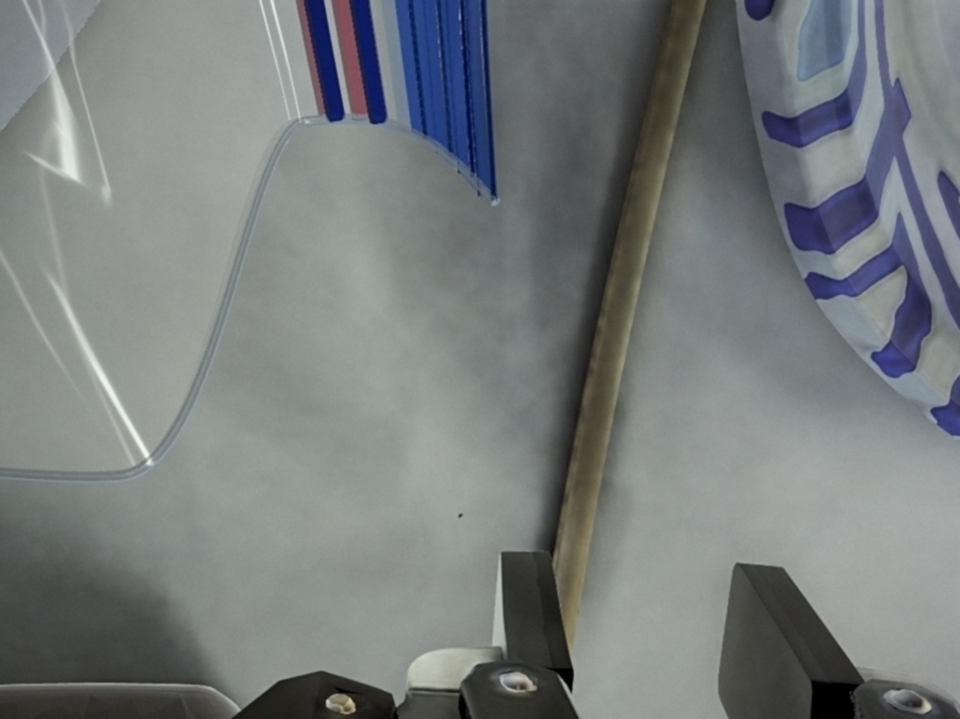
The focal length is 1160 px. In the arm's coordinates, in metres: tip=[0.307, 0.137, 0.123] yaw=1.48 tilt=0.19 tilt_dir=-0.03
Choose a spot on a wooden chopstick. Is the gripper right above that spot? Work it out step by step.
Wooden chopstick: at (673, 77)
Where the gripper would land: (605, 520)
Gap right in the image ≈ 0.000 m
Gap up in the image ≈ 0.074 m
Image right, in the arm's axes = (cos(yaw), sin(yaw)) = (cos(1.48), sin(1.48)) = (0.091, 0.996)
Image up, in the arm's axes = (-sin(yaw), cos(yaw)) = (-0.996, 0.091)
Move = gap right * image right + gap up * image up = 0.000 * (0.091, 0.996) + 0.074 * (-0.996, 0.091) = (-0.074, 0.007) m
Goal = tip + move = (0.307, 0.137) + (-0.074, 0.007) = (0.233, 0.144) m
Distance to move = sqrt((-0.074)^2 + 0.007^2) = 0.074 m
Lined up (within 0.02 m)? 0.074 >= 0.02, so no
